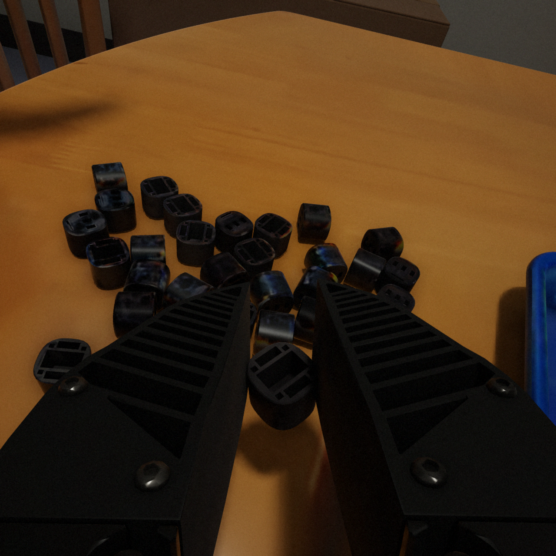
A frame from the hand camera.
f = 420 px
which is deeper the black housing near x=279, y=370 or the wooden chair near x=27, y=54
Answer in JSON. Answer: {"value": "wooden chair"}
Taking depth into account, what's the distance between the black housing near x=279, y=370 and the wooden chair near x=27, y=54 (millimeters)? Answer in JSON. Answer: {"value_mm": 822}
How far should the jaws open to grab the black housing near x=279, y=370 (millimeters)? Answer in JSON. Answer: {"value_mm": 17}
